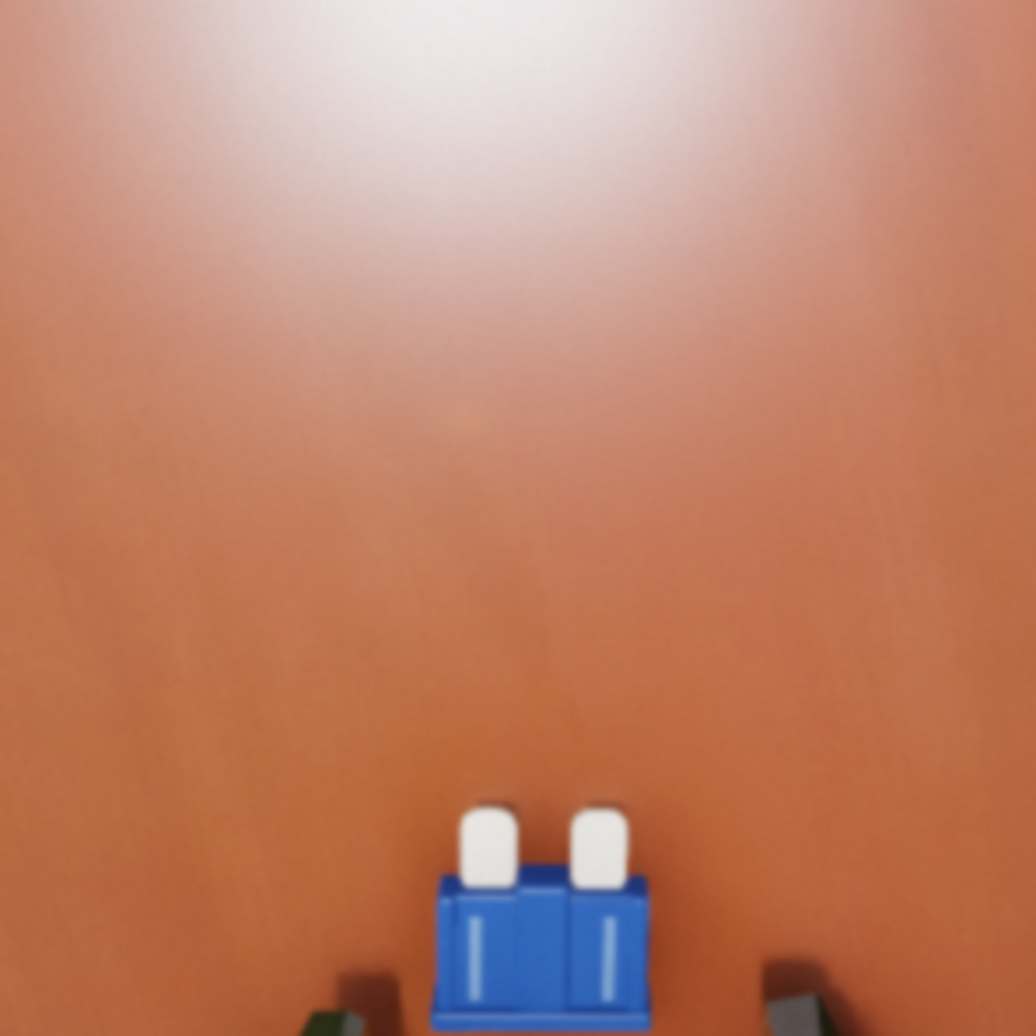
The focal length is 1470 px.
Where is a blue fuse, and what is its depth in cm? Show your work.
Pixel: (530, 922)
Endpoints: (438, 920), (650, 920)
Size in the image = 650 − 438 = 212 px
Actual size ≈ 1.8 cm
Depth = focal length × actual size ÷ size in the image = 1470 × 1.8 ÷ 212 = 12.5 cm
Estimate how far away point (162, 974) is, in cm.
13.1
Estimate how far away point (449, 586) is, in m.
0.13
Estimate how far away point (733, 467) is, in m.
0.12
